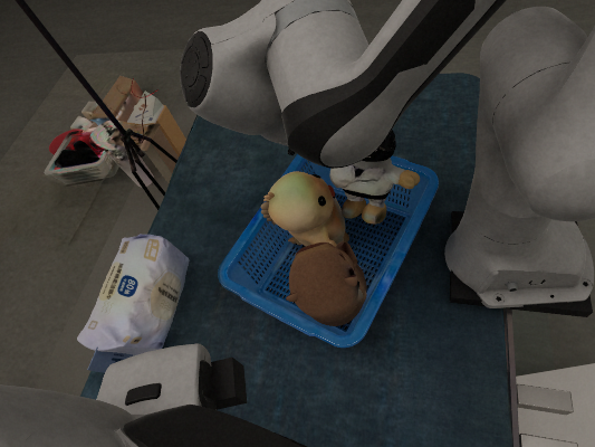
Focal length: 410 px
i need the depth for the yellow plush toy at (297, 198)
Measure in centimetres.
63.3

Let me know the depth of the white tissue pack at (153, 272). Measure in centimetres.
69.4

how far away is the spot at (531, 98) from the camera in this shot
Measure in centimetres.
37.6

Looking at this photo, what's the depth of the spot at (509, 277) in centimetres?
61.1

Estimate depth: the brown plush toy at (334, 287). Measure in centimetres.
55.6

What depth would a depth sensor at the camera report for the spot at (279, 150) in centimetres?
95.1

